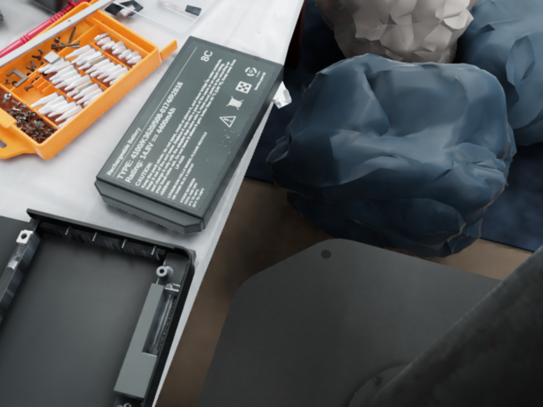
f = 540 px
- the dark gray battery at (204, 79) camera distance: 39 centimeters
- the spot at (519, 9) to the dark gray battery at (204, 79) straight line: 105 centimeters
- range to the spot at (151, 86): 41 centimeters
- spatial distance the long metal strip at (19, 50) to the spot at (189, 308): 23 centimeters
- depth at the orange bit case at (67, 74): 40 centimeters
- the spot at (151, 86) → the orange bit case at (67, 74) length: 6 centimeters
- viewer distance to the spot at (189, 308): 34 centimeters
